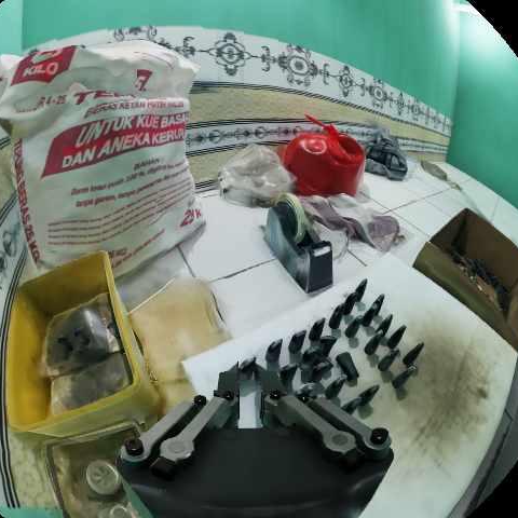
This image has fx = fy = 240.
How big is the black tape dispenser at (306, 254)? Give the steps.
True size ≈ 17.5 cm
Edges: (271, 207), (329, 284)
Size in the image = √((329 - 271)² + (284 - 207)²) = 96 px
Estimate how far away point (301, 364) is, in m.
0.163
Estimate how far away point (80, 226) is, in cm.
27.6
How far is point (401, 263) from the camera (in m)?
0.275
